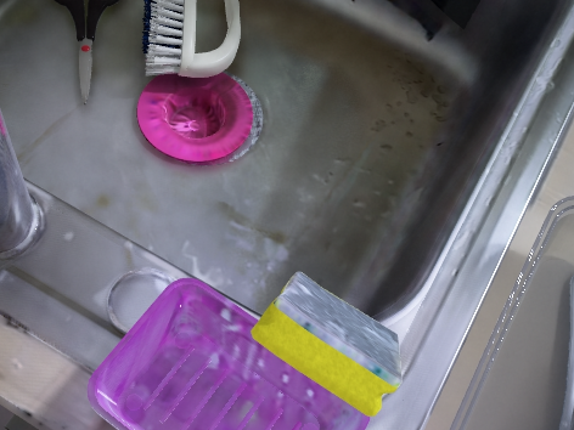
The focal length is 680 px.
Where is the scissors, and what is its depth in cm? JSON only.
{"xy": [84, 61], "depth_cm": 64.7}
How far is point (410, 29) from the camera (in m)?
0.687
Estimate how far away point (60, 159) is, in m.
0.611
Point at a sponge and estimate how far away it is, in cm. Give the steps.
Pixel: (326, 346)
Opposite edges: (272, 302), (399, 386)
Apparent size = sqrt((399 - 272)**2 + (386 - 302)**2) = 152 px
Real size ~ 6.8 cm
Distance = focal length * real size / apparent size = 680 * 6.8 / 152 = 30.4 cm
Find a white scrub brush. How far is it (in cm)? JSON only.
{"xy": [175, 52], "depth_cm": 61.5}
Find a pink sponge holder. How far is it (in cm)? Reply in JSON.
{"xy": [263, 416], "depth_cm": 37.1}
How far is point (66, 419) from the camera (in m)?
0.367
